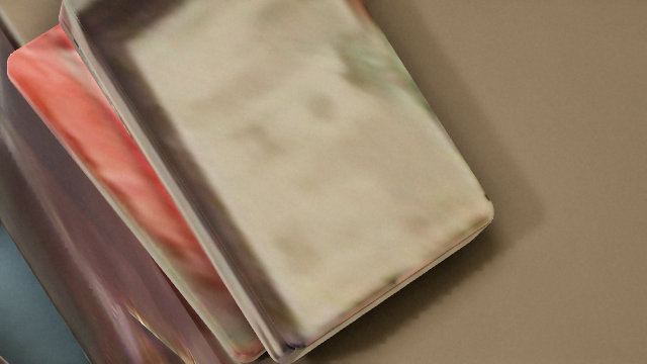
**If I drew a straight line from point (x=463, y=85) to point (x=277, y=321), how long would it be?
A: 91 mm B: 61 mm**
A

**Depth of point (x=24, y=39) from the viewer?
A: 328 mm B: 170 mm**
A

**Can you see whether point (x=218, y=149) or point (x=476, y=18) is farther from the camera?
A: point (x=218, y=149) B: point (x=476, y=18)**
B

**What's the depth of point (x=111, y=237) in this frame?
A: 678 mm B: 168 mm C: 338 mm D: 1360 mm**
C

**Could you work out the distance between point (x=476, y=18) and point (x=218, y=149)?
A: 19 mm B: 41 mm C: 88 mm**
C

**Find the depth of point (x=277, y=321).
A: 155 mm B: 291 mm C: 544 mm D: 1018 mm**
B

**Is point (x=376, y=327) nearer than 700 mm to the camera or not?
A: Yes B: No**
A

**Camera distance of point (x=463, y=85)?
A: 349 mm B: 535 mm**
A

